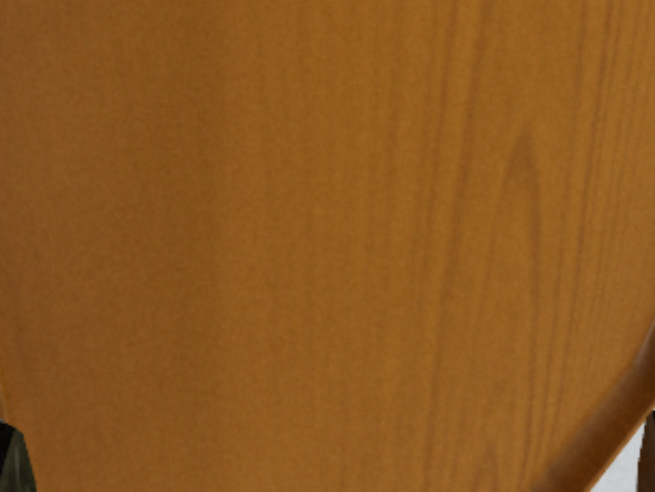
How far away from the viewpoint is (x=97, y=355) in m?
0.20

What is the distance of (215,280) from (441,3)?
6.4 centimetres

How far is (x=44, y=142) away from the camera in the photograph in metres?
0.17

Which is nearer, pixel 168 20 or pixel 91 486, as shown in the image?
pixel 168 20

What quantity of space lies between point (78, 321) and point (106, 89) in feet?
0.11

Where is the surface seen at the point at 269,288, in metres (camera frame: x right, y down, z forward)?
(-0.010, 0.007, 0.236)

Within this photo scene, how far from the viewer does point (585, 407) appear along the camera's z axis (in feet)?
1.39

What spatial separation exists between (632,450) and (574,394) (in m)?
0.11

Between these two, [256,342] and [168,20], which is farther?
[256,342]

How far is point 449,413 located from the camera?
1.085 feet

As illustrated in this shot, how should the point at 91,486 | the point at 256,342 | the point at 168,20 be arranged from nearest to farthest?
the point at 168,20, the point at 91,486, the point at 256,342

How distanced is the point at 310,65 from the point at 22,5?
0.211ft

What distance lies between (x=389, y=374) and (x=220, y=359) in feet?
0.22

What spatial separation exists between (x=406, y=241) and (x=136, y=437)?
7.4 centimetres

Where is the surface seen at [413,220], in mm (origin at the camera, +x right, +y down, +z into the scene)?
(16, -5, 270)

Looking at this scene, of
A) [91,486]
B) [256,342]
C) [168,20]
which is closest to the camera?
[168,20]

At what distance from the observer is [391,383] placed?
0.967 feet

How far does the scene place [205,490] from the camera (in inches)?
9.72

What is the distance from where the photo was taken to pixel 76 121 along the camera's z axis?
0.582 feet

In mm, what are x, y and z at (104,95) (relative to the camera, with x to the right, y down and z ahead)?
(-28, -19, 180)

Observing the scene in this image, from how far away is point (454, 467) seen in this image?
34.9cm

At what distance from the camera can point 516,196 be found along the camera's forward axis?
309 millimetres
